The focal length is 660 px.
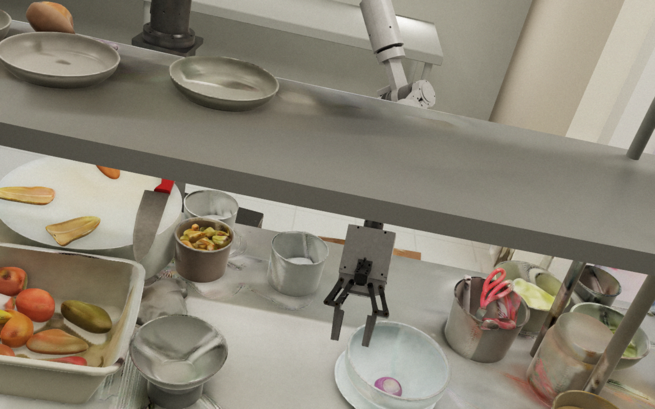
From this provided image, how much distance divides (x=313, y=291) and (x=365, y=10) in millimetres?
655

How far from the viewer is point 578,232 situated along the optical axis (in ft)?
2.890

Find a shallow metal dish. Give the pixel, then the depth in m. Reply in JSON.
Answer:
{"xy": [195, 82], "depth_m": 1.046}

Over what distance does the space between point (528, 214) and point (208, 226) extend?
0.748 metres

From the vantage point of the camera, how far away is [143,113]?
92.4cm

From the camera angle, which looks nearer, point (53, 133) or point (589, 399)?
point (53, 133)

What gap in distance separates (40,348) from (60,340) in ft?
0.109

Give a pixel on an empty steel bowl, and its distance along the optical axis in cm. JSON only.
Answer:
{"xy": [195, 354], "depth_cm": 113.2}

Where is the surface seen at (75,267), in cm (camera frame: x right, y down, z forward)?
(-46.4, 11.5, 121.4)

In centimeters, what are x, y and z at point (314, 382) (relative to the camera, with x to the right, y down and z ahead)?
(-2.4, 32.5, 120.4)

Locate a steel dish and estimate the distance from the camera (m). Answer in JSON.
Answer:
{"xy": [73, 51], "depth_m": 1.045}

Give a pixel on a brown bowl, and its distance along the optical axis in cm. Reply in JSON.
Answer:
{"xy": [205, 270], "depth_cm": 135.0}

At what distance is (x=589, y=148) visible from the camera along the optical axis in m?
1.153

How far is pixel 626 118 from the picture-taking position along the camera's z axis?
2.561m

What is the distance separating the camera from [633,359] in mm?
1324

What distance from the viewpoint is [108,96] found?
947 millimetres

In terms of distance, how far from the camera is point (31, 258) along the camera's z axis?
1.201 metres

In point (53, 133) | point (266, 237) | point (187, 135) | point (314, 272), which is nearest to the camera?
point (53, 133)

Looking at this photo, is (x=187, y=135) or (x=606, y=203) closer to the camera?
(x=187, y=135)

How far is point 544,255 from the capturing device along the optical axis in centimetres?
294.6

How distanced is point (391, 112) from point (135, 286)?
1.797ft
